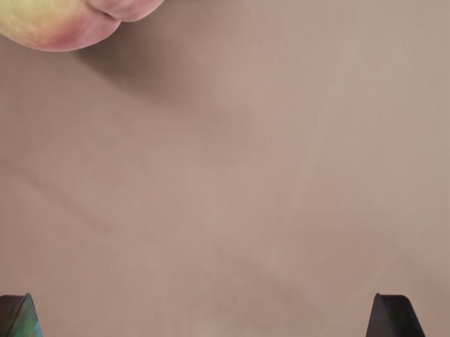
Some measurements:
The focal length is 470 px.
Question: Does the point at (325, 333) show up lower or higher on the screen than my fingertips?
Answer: lower

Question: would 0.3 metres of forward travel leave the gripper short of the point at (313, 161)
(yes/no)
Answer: no

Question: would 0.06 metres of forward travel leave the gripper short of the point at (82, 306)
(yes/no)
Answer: yes

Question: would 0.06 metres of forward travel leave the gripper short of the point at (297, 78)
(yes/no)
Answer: yes

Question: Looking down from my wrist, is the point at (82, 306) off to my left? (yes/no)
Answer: yes

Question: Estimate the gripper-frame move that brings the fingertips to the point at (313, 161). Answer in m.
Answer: 0.053 to the right, 0.030 down, 0.126 forward

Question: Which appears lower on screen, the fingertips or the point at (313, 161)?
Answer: the fingertips

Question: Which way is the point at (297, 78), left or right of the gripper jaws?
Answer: right

